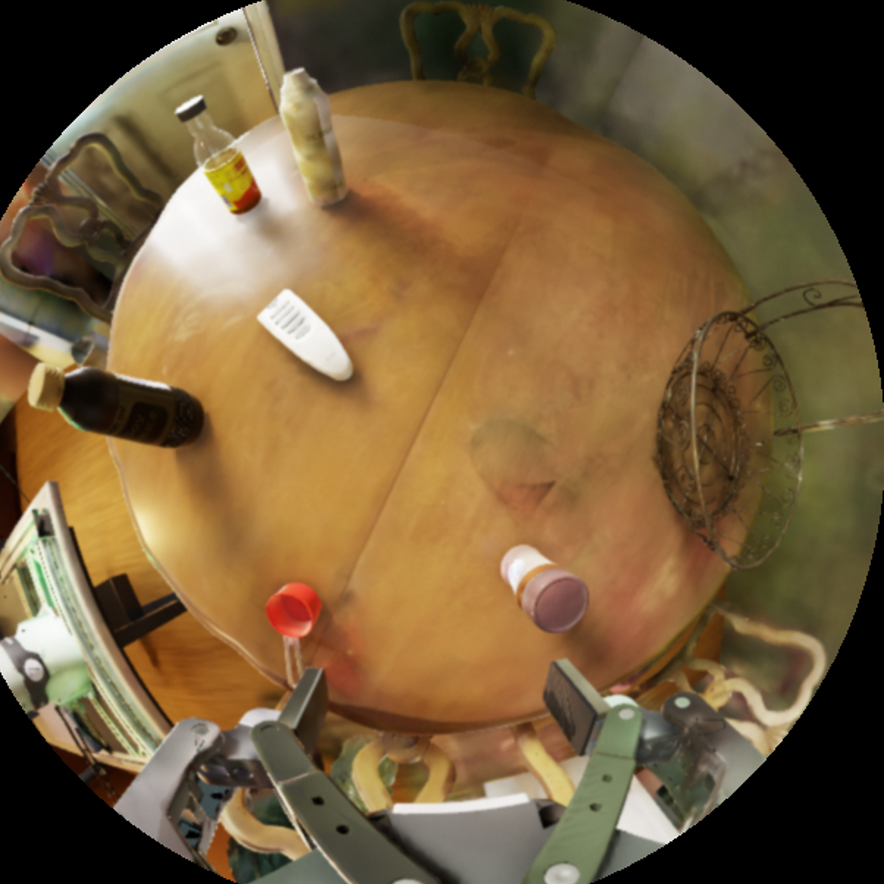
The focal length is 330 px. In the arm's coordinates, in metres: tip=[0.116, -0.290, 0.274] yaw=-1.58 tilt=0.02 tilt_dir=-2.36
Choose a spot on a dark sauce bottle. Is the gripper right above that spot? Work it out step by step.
Dark sauce bottle: at (107, 416)
Going straight down, the gripper lands at: (422, 554)
Gap right in the picture ≈ -0.259 m
Gap up in the picture ≈ 0.125 m
Picture right, in the arm's axes = (cos(yaw), sin(yaw)) = (cos(-1.58), sin(-1.58)) = (-0.009, -1.000)
Picture up, in the arm's axes = (-sin(yaw), cos(yaw)) = (1.000, -0.009)
Move = gap right × picture right + gap up × picture up = -0.259 × (-0.009, -1.000) + 0.125 × (1.000, -0.009) = (0.127, 0.258) m
Target = tip + move = (0.116, -0.290) + (0.127, 0.258) = (0.243, -0.032) m
Length of the move = √(0.127² + 0.258²) = 0.288 m
Lined up (within 0.02 m)? 0.288 ≥ 0.02, so no
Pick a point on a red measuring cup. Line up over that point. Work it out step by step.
Red measuring cup: at (298, 620)
Going straight down, the gripper lands at: (422, 554)
Gap right in the picture ≈ -0.135 m
Gap up in the picture ≈ -0.081 m
Picture right, in the arm's axes = (cos(yaw), sin(yaw)) = (cos(-1.58), sin(-1.58)) = (-0.009, -1.000)
Picture up, in the arm's axes = (-sin(yaw), cos(yaw)) = (1.000, -0.009)
Move = gap right × picture right + gap up × picture up = -0.135 × (-0.009, -1.000) + (-0.081) × (1.000, -0.009) = (-0.080, 0.136) m
Target = tip + move = (0.116, -0.290) + (-0.080, 0.136) = (0.036, -0.154) m
Length of the move = √((-0.080)² + 0.136²) = 0.158 m
Lined up before moving (within 0.02 m)? 0.158 ≥ 0.02, so no
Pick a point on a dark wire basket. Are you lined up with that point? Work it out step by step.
Dark wire basket: at (720, 552)
Going straight down, the gripper lands at: (422, 554)
Gap right in the picture ≈ 0.294 m
Gap up in the picture ≈ -0.005 m
Picture right, in the arm's axes = (cos(yaw), sin(yaw)) = (cos(-1.58), sin(-1.58)) = (-0.009, -1.000)
Picture up, in the arm's axes = (-sin(yaw), cos(yaw)) = (1.000, -0.009)
Move = gap right × picture right + gap up × picture up = 0.294 × (-0.009, -1.000) + (-0.005) × (1.000, -0.009) = (-0.008, -0.294) m
Target = tip + move = (0.116, -0.290) + (-0.008, -0.294) = (0.108, -0.584) m
Length of the move = √((-0.008)² + (-0.294)²) = 0.294 m
Lined up (within 0.02 m)? 0.294 ≥ 0.02, so no
